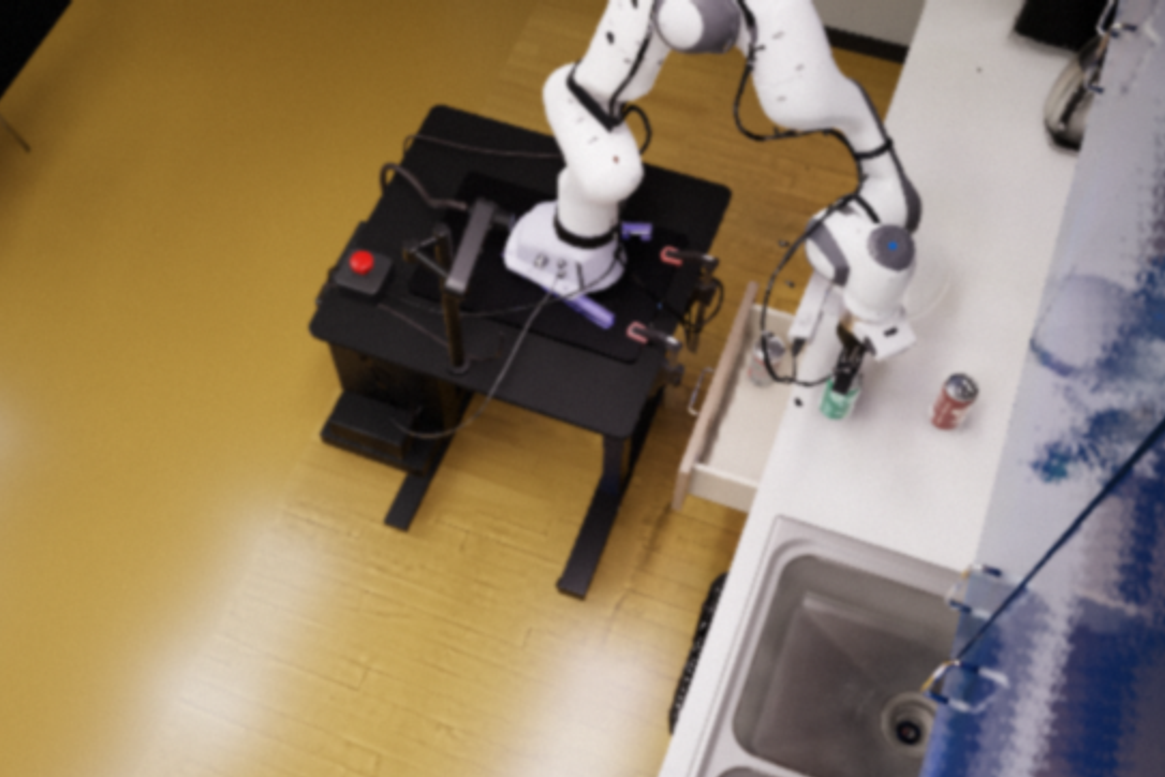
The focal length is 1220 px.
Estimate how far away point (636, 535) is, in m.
2.985
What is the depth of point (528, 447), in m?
3.104
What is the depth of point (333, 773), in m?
2.765
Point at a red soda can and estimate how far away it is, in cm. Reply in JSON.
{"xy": [951, 408], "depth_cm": 202.7}
